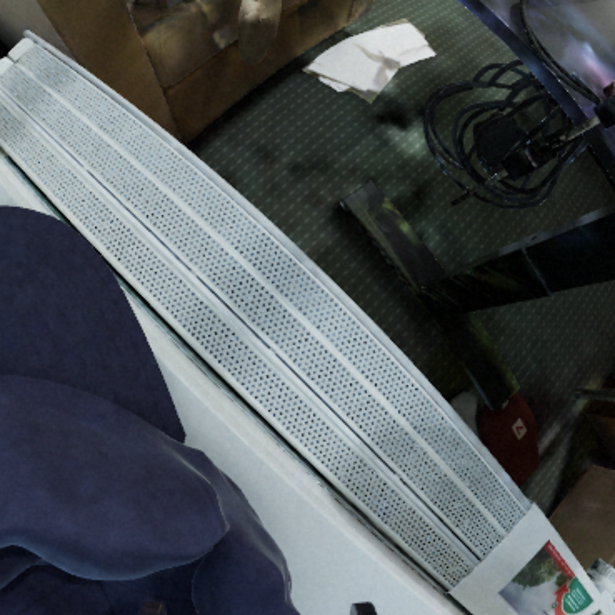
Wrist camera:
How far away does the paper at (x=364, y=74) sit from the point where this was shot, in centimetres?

around 103.9 centimetres

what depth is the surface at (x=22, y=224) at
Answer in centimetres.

around 13.0 centimetres

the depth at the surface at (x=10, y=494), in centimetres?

around 6.5 centimetres

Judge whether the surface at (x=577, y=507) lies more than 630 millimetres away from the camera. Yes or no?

yes

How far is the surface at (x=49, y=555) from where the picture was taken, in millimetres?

around 67 millimetres

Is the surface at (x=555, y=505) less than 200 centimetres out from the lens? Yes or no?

yes

